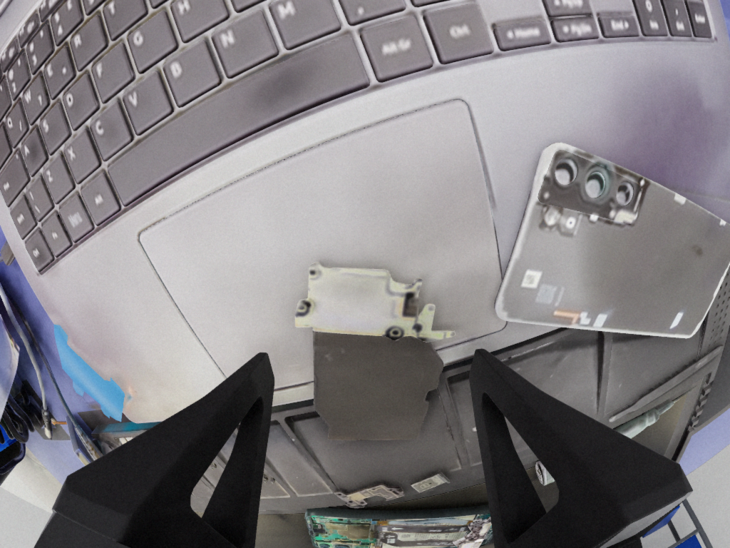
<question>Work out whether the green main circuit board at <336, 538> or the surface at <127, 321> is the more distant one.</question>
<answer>the green main circuit board at <336, 538></answer>
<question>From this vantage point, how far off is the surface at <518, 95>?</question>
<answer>8.4 cm</answer>
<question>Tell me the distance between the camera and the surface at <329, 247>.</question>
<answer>10.8 cm</answer>
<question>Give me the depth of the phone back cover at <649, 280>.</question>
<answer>10.9 cm</answer>
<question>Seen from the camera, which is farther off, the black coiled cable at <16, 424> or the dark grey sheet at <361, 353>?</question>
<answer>the black coiled cable</answer>
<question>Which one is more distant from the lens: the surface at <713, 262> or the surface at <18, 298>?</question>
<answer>the surface at <18, 298></answer>
